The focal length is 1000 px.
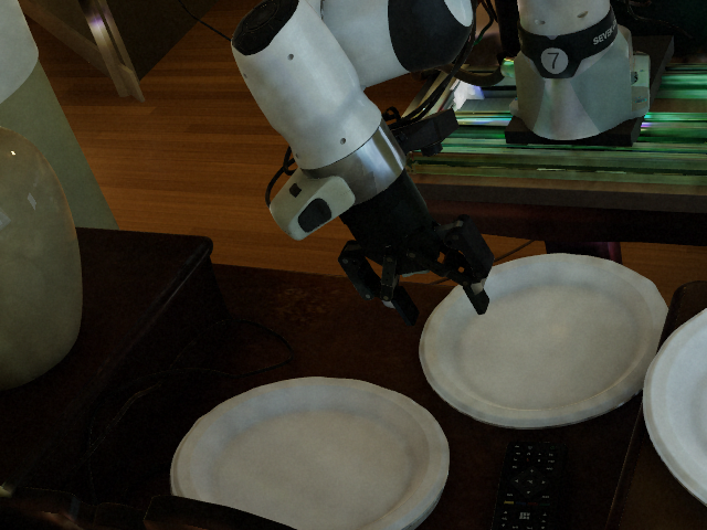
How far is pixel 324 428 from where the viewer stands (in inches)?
39.40

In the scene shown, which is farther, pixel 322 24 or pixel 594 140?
pixel 594 140

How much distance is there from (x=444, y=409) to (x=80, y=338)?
389mm

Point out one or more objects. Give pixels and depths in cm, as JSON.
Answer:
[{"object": "black remote control", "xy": [531, 508], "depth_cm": 86.3}]

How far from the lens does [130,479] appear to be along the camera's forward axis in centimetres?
104.7

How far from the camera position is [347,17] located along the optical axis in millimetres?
868

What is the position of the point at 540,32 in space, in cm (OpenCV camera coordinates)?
(22.9, -28.4, 122.4)

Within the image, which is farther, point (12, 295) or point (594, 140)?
point (594, 140)

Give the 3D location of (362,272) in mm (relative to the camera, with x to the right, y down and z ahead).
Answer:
(9, 7, 992)

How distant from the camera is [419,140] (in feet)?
3.053

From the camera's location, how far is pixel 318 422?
1011 mm

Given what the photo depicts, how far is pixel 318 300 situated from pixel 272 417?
222 mm

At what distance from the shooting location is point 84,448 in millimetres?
1002

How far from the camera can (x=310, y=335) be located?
3.806 feet

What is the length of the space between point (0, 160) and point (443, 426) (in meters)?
0.493

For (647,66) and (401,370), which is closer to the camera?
(401,370)

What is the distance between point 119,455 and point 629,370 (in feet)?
1.733

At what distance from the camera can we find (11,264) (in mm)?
909
